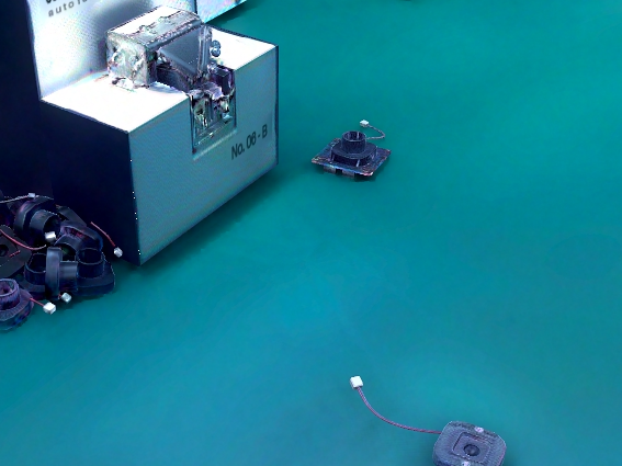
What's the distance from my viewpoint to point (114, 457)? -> 15.3 in.
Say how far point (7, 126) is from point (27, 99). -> 1.1 in.
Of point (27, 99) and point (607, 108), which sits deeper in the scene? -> Point (607, 108).
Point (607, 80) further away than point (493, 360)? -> Yes.
